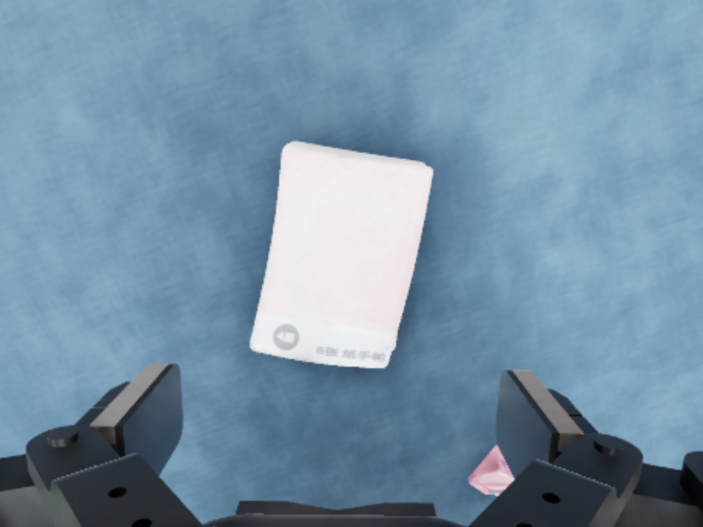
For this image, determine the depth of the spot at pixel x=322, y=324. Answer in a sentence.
In this image, the depth of the spot at pixel x=322, y=324 is roughly 0.199 m.

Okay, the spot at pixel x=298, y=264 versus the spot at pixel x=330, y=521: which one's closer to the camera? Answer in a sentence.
Between the spot at pixel x=298, y=264 and the spot at pixel x=330, y=521, the one that comes first in depth is the spot at pixel x=330, y=521.

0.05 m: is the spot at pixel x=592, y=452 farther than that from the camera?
yes

